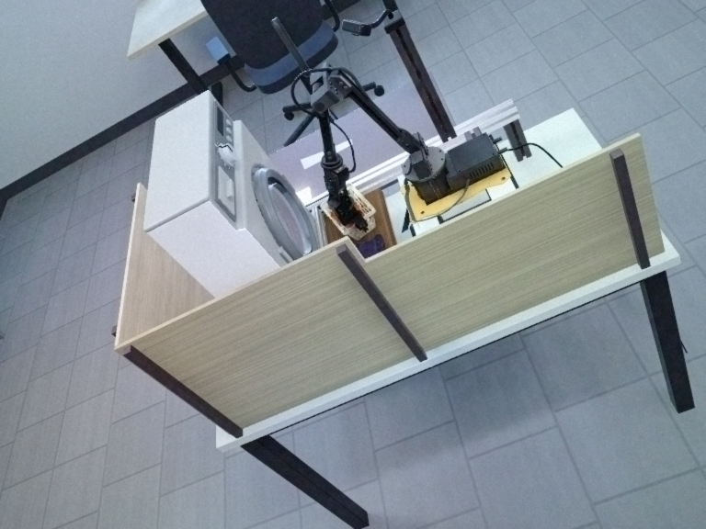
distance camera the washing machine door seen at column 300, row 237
1.50 m

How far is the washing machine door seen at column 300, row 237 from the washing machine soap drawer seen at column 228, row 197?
0.31 m

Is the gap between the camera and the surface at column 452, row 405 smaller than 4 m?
Yes

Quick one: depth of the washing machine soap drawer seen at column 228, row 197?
1.23 m

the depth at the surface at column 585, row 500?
1.86 m

